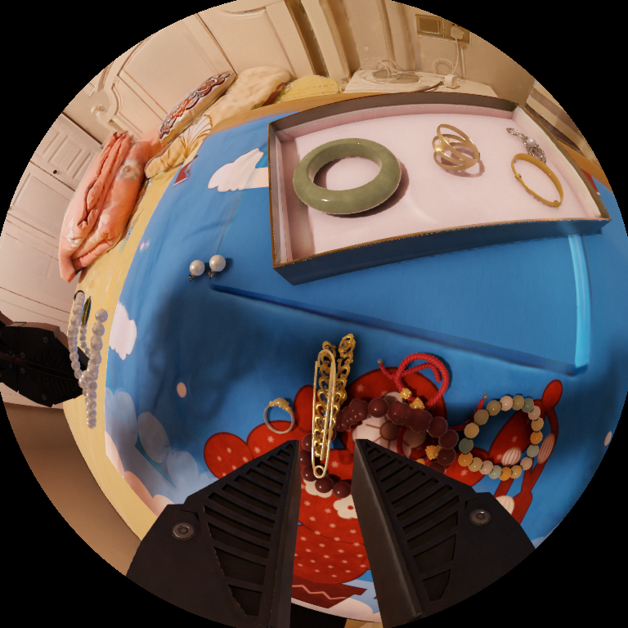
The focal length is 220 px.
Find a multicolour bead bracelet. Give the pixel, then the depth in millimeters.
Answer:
(536, 425), 74 millimeters

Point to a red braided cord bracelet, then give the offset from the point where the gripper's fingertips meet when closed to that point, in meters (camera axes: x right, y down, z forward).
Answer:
(419, 404), offset (0.051, -0.011, 0.032)

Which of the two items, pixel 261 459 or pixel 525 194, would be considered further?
pixel 525 194

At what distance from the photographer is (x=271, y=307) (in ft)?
0.49

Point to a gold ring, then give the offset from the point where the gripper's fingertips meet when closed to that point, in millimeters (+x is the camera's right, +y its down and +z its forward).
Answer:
[470,161], offset (110, -171, 38)

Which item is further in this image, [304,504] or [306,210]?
[306,210]

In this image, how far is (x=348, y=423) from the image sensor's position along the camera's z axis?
10.9cm

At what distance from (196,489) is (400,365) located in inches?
7.96

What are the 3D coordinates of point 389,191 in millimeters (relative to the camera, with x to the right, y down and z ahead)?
(50, -82, 127)

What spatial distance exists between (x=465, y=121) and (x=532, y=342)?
22.9cm

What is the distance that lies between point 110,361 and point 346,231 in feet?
1.08

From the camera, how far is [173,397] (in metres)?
0.16

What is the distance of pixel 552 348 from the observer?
86mm

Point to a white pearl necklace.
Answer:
[95, 360]

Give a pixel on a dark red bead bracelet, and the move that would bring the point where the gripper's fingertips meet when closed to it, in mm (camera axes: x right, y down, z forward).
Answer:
(354, 410), offset (16, -8, 38)

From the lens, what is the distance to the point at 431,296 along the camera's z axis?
120 millimetres

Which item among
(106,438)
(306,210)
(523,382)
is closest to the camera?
(523,382)

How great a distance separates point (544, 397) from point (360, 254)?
0.16 meters

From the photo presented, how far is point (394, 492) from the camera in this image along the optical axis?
4.2 centimetres

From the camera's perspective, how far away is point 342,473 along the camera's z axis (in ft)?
0.37

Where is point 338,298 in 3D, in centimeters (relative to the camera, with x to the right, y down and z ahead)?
(1.5, -1.0, 13.7)

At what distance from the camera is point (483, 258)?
113mm

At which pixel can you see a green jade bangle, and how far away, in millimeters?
(314,195), 138 millimeters
